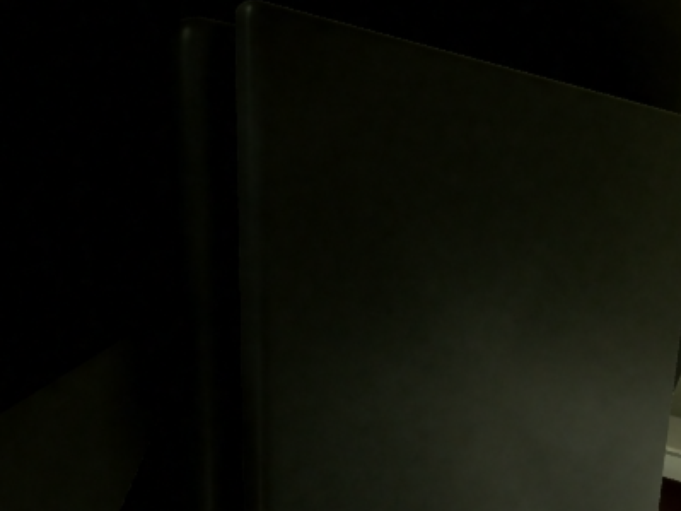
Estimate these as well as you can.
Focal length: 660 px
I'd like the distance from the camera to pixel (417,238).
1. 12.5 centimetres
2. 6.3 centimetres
1
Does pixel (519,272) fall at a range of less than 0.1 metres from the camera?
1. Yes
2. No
2
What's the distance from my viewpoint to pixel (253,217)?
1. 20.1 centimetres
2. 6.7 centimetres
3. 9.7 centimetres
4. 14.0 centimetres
3
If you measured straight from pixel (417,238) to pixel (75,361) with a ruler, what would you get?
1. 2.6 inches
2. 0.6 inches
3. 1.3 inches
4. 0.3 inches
1
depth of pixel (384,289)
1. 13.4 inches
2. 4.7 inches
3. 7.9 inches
2
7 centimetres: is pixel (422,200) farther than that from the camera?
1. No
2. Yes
2
